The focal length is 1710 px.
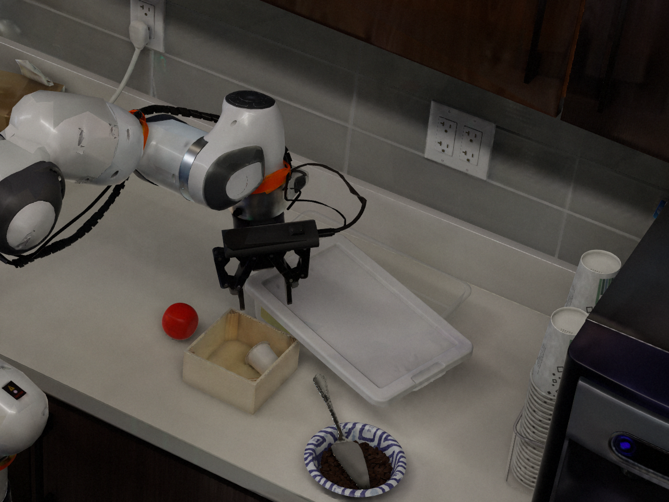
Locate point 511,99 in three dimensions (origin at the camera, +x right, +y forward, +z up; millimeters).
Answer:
(237, 2299, 203)

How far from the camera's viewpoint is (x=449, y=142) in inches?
111.12

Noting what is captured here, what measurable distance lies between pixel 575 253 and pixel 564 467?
0.64m

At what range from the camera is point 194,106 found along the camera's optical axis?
307.4cm

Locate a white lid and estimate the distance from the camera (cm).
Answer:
(327, 306), 267.4 cm

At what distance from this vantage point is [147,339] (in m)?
2.76

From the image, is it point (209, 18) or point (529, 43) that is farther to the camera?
point (209, 18)

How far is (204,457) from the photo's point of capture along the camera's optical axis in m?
2.58

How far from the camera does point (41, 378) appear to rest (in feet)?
8.78

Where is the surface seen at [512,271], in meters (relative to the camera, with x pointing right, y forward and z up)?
(0.299, 2.884, -0.035)

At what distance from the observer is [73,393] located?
8.711 feet

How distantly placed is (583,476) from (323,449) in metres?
0.45

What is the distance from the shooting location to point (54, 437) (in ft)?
9.08

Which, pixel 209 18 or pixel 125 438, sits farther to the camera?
pixel 209 18

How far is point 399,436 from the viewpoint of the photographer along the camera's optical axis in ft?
8.64

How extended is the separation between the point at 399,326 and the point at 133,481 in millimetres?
494

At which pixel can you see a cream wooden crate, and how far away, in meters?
[211, 361], 2.719 meters

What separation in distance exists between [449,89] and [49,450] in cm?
87.6
